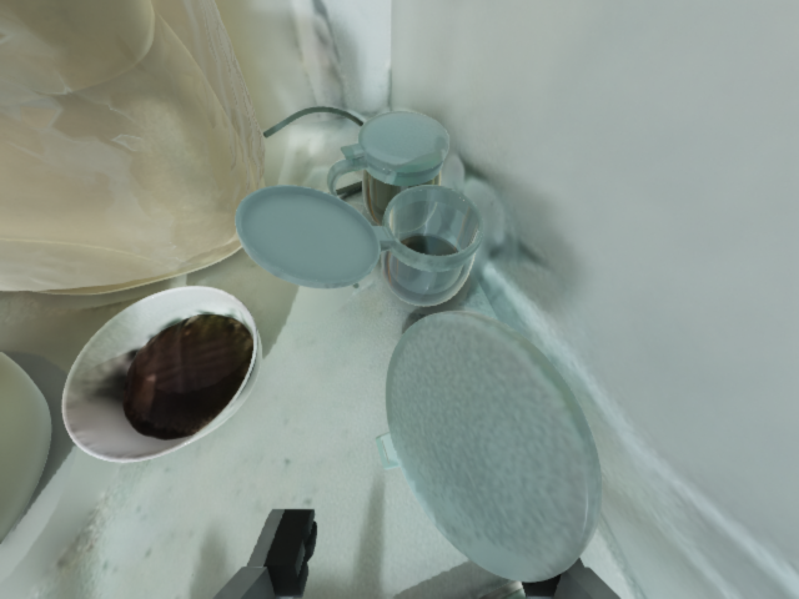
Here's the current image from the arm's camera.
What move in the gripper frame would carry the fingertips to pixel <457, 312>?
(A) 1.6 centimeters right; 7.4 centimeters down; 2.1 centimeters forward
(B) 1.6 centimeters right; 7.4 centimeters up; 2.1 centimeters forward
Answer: B
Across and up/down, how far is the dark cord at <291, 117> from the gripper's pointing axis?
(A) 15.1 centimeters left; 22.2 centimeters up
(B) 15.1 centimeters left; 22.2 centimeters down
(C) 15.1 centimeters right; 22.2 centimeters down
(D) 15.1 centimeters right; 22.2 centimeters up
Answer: A
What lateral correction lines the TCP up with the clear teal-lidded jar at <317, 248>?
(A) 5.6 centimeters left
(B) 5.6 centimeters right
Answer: A
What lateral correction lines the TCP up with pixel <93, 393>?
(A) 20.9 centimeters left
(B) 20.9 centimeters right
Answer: A
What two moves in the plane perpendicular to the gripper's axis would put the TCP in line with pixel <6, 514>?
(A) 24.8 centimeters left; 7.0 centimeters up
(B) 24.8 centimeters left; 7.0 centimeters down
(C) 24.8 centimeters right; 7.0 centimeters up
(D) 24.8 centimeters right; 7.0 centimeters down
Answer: B
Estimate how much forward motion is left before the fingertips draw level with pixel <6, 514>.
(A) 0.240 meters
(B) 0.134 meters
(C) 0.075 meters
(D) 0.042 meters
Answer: D
